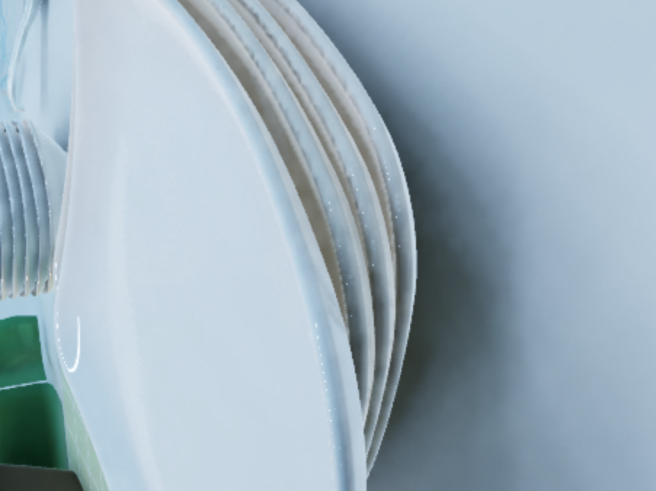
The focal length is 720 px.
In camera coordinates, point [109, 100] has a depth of 277 millimeters.
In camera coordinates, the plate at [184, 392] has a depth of 240 millimeters.
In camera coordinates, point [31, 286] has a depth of 456 millimeters.
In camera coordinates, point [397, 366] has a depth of 159 millimeters.
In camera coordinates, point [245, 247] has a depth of 182 millimeters.
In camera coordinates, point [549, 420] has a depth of 158 millimeters.
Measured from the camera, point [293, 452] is 169 millimeters away.
